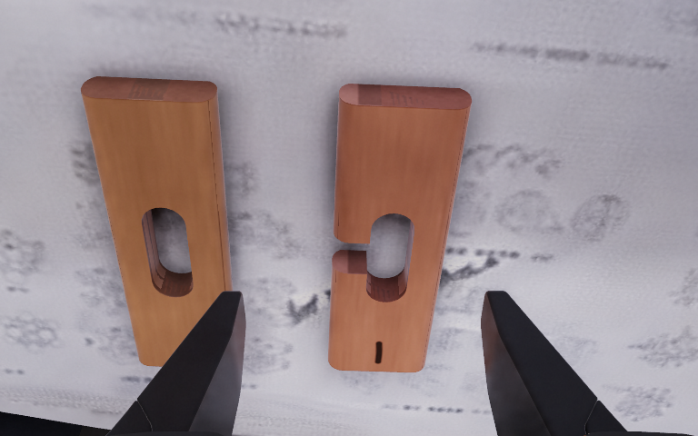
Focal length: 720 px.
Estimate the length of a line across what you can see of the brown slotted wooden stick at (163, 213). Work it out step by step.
True size ≈ 2.9 cm
Edge pixels: (110, 225), (226, 200)
Size in the image = √((226 − 110)² + (225 − 200)²) = 119 px
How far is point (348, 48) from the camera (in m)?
0.154
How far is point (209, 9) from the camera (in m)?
0.148
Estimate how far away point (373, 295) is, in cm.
19.1
